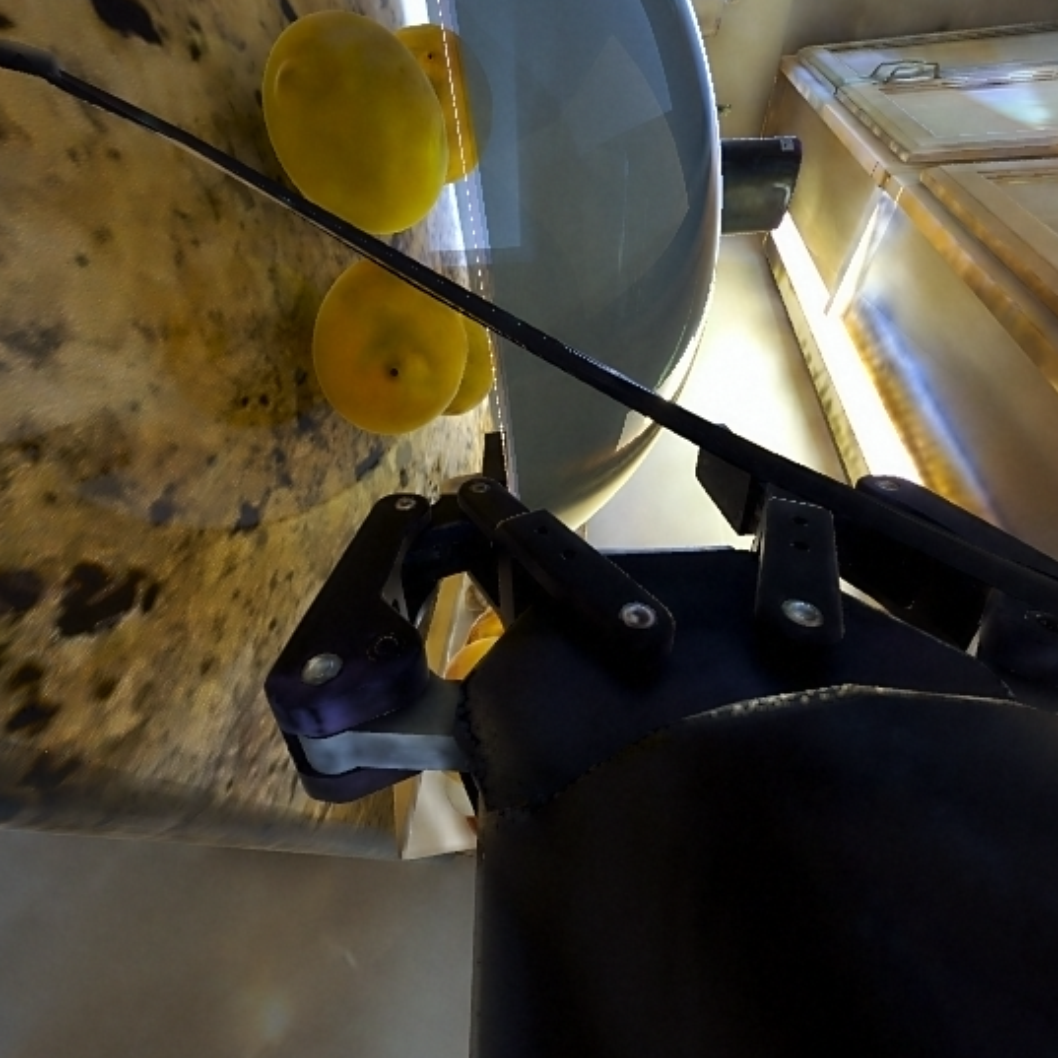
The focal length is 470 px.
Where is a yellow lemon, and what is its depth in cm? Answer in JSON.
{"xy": [373, 144], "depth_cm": 14.3}
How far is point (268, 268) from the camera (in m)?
0.164
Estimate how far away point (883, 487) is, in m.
0.112
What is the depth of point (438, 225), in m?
0.316
